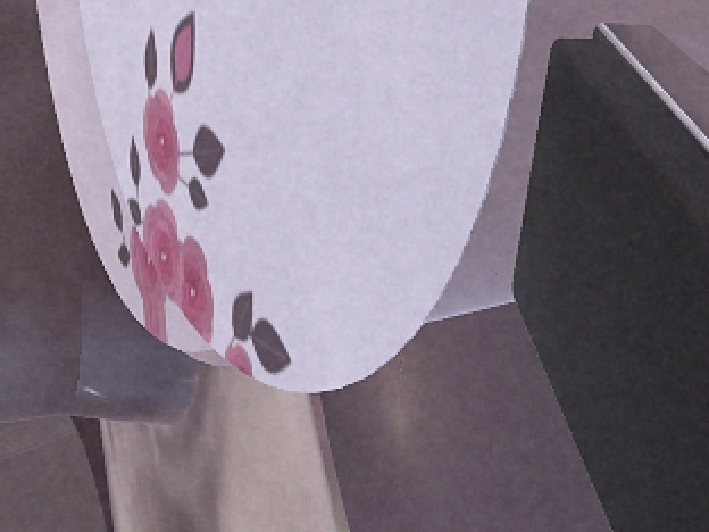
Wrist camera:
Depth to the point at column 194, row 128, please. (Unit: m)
0.245 m.
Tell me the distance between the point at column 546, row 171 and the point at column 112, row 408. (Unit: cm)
43.0 cm.
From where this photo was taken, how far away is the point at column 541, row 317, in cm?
8.4 cm.
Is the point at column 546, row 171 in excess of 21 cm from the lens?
No.
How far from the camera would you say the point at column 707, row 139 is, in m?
0.067 m.
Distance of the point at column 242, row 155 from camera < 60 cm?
Yes.
